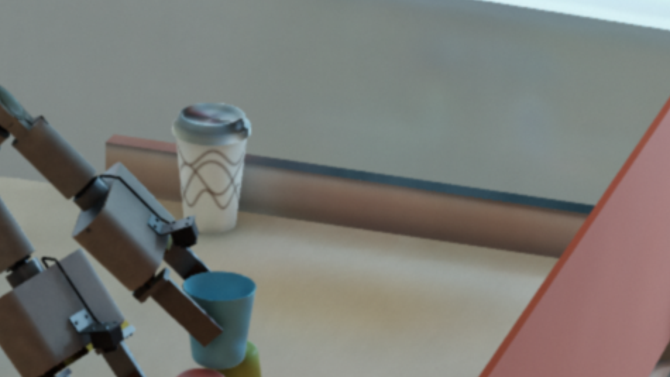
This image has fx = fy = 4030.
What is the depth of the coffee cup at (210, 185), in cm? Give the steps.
Physical size ~ 7.2 cm
Edge pixels: (180, 185), (240, 185)
Size in the image = 240 - 180 = 60 px
Depth = focal length * physical size / size in the image = 4030 * 7.2 / 60 = 483.6 cm
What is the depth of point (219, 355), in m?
4.098
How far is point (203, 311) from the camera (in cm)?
405.6
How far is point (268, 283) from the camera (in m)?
4.738
